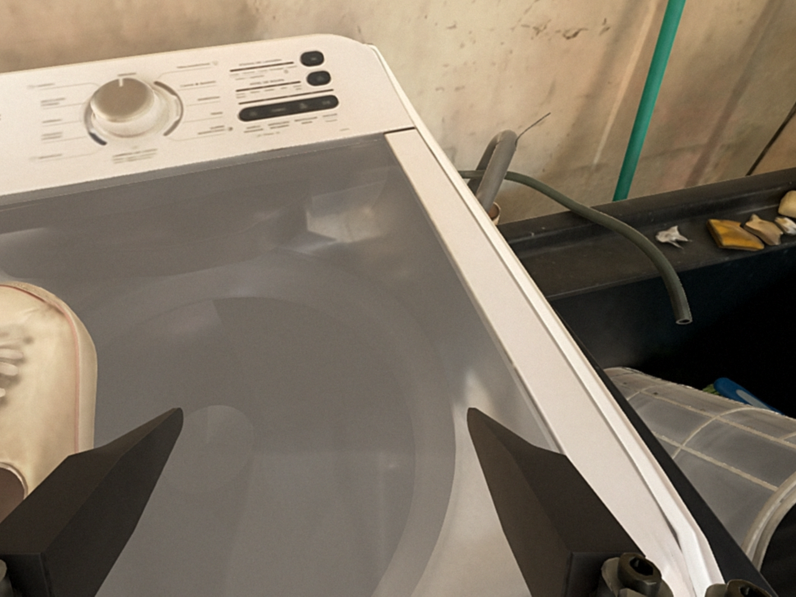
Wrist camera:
Operator: camera to the point at (680, 528) distance pls
Measure in meters.
Robot: The point at (680, 528) sits about 0.21 m away.
Operator: camera to the white washing machine at (239, 101) distance pls
Measure in meters.
Robot: The white washing machine at (239, 101) sits about 0.43 m away.
Operator: camera to the point at (15, 299) distance pls
Measure in meters.
Robot: The point at (15, 299) sits about 0.25 m away.
